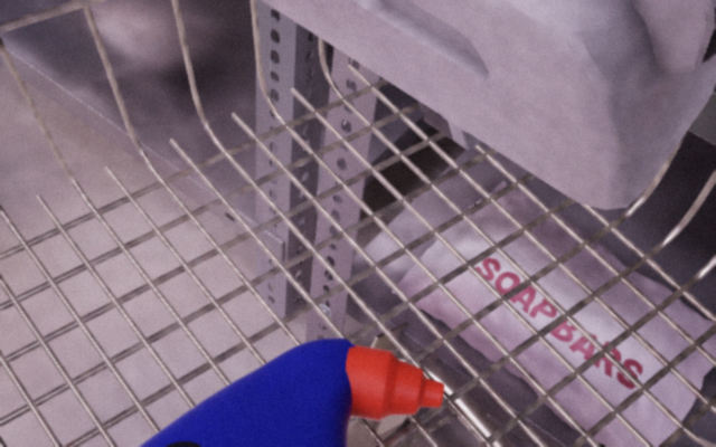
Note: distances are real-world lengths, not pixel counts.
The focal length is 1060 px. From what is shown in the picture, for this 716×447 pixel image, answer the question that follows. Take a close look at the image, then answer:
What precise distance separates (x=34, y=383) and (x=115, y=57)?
0.316 meters

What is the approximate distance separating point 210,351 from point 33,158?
0.981ft

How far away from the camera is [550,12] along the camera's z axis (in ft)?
0.511

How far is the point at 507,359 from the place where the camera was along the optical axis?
0.468m

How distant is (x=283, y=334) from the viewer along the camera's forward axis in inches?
38.58

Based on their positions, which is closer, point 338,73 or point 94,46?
point 338,73

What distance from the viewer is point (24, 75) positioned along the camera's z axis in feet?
3.336

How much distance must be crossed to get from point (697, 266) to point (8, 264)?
2.074 ft

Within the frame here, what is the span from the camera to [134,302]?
98.9 centimetres

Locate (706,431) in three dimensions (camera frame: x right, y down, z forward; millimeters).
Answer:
(269, 161, 815)

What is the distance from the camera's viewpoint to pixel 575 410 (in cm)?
78.9

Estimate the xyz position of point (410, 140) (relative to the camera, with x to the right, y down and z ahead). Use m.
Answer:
(0.049, -0.079, 1.003)

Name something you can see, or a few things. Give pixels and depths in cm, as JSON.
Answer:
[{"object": "silver wire shopping cart", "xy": [478, 418], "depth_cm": 78.9}]

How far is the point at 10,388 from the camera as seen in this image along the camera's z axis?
923mm

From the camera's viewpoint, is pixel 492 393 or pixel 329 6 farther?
pixel 492 393

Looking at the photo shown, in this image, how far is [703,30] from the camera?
15.3 centimetres

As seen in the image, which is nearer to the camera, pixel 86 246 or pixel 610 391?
pixel 610 391

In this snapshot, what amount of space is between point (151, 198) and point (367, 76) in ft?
1.526
